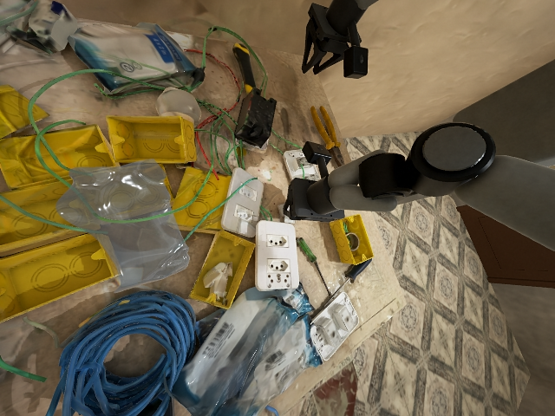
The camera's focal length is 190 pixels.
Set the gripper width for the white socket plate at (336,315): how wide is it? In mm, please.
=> 118
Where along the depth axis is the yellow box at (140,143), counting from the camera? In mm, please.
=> 319
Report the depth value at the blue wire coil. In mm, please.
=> 200
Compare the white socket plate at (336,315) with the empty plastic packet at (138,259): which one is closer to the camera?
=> empty plastic packet
